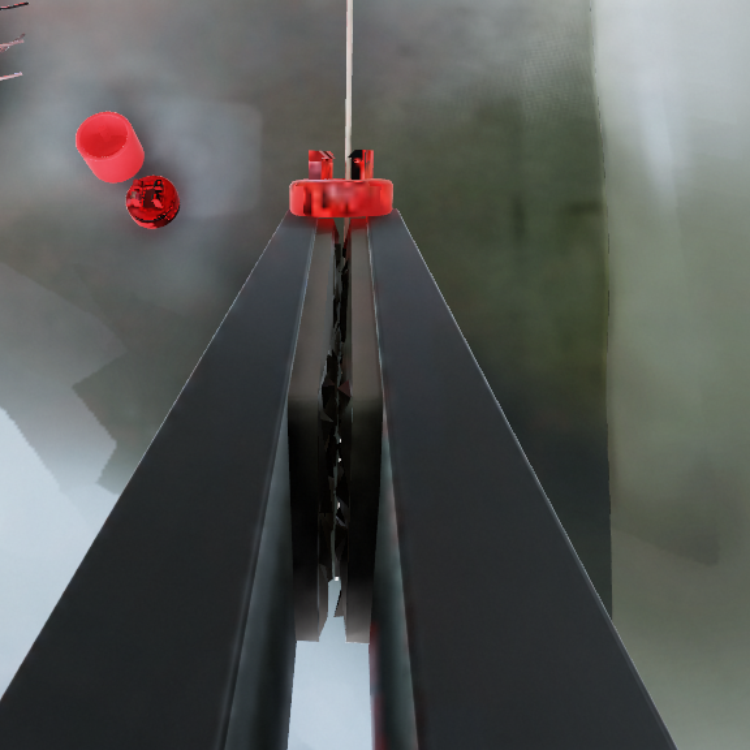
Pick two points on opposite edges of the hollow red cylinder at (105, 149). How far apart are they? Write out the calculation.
Physical size ≈ 1.4 cm
Edges: (87, 162), (133, 131)
Size in the image = √((133 - 87)² + (162 - 131)²) = 55 px
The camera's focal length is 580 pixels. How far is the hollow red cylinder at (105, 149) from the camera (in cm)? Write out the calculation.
Distance from the camera = focal length · physical size / size in the image = 580 · 1.4 / 55 = 14.8 cm
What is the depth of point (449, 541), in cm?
2.6
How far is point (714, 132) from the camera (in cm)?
14.4
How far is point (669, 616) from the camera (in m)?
0.12
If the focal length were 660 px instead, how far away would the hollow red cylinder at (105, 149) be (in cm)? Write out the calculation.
Distance from the camera = focal length · physical size / size in the image = 660 · 1.4 / 55 = 16.8 cm
